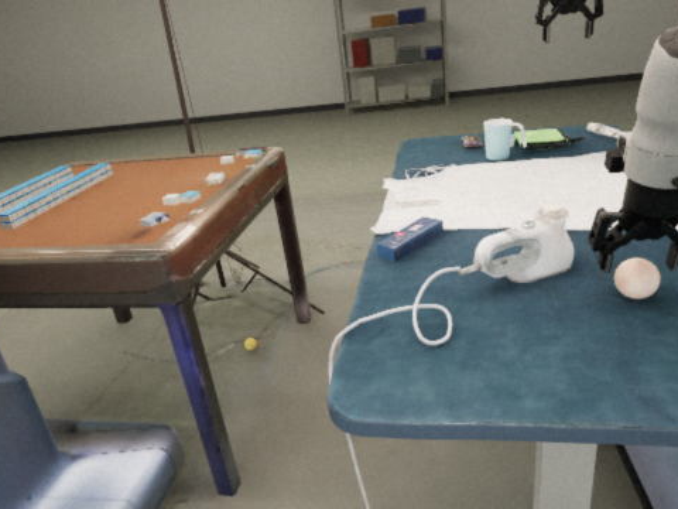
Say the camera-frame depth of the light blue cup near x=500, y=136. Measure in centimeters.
147.5
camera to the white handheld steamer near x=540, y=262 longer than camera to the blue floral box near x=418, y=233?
No
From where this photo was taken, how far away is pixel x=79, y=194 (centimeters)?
182.6
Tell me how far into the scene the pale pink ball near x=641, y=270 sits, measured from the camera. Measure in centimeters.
77.8
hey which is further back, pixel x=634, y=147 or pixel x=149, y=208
pixel x=149, y=208
